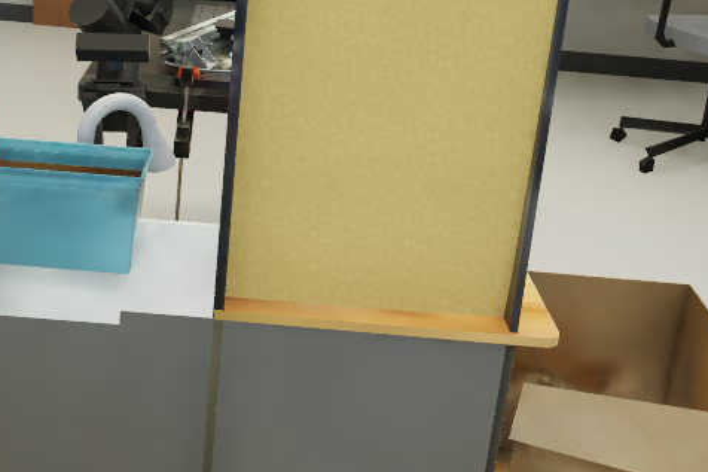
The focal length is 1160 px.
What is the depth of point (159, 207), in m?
3.257
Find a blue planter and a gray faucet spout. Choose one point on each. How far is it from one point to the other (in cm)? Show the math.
Blue planter: at (82, 192), depth ≈ 123.9 cm
Gray faucet spout: at (98, 107), depth ≈ 132.7 cm
Offset in the image plane ≈ 9.8 cm
Depth offset = 132.7 − 123.9 = 8.8 cm
Distance = √(offset in the image plane² + depth offset²) = √(9.8² + 8.8²) = 13.2 cm
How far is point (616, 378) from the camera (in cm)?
208.6
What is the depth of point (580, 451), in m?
1.661
